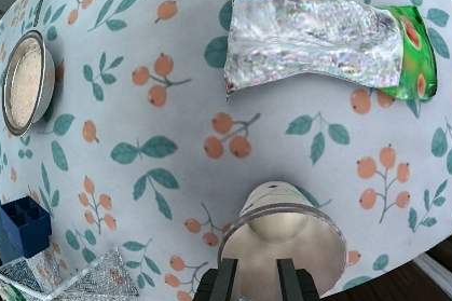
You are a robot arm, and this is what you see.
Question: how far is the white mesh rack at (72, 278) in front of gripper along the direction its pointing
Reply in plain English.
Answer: The white mesh rack at (72, 278): 31 mm.

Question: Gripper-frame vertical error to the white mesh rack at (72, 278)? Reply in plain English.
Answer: For the arm to point straight at the white mesh rack at (72, 278), its up/down shift in the end effector's frame is 68 mm down.

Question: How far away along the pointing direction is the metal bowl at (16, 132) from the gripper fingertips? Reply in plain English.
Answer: About 78 mm, forward only.

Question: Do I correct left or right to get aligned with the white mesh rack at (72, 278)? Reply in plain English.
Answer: For the white mesh rack at (72, 278), it's left.

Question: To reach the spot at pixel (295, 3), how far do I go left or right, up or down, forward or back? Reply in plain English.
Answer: Roughly 27 mm to the right, 154 mm up and 75 mm forward.

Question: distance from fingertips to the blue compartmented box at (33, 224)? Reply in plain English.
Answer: Around 314 mm, I'd say.

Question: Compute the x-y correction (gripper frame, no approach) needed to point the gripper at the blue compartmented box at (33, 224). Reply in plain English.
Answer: In the gripper's frame, pointing the fingers straight at the blue compartmented box at (33, 224) calls for a shift of 297 mm to the left and 65 mm down.

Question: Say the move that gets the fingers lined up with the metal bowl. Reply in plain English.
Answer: Move 301 mm to the left and 58 mm up.

